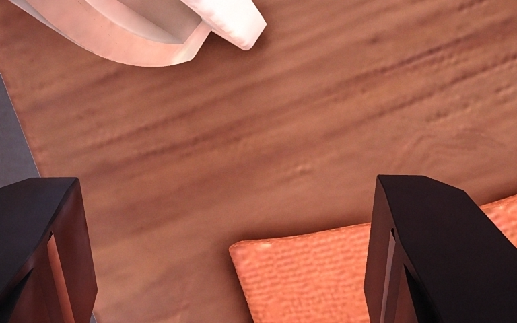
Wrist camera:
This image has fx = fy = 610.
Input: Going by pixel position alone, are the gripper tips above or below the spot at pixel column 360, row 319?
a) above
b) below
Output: a)
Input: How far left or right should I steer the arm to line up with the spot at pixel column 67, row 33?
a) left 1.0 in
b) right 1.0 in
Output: a)
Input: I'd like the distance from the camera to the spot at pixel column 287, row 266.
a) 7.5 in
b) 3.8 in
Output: a)
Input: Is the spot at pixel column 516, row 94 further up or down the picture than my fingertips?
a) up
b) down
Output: a)
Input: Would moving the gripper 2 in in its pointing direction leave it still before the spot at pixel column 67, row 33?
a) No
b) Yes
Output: a)
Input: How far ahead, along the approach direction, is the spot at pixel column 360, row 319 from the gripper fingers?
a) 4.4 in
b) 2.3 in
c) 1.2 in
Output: b)
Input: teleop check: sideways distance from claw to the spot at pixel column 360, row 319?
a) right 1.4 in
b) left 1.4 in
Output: a)
